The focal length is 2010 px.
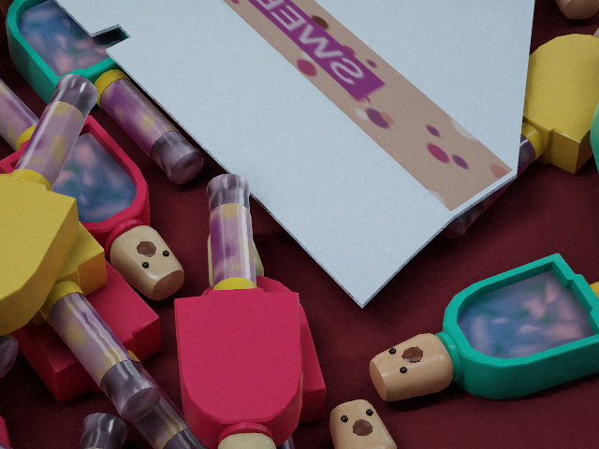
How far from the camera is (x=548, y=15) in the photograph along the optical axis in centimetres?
113.1

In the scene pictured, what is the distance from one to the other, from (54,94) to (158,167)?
0.290ft

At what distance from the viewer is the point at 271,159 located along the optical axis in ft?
3.33

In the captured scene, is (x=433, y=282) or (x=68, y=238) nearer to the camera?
(x=68, y=238)

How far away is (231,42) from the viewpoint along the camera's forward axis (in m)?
1.07

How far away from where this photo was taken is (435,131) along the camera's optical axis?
102.8cm

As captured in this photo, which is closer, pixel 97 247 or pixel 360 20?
pixel 97 247

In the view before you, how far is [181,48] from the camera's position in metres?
1.07

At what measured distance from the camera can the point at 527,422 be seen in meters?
0.95

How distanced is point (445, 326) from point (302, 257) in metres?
0.10

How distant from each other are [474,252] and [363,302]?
0.277ft

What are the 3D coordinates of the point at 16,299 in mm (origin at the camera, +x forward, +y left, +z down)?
(896, 126, 34)

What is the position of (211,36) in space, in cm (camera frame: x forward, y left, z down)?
(107.2, 4.7, -10.1)

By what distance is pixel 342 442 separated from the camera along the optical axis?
911 millimetres

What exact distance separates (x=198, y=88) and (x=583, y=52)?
0.21 meters

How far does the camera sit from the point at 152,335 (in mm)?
957

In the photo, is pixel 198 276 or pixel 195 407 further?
pixel 198 276
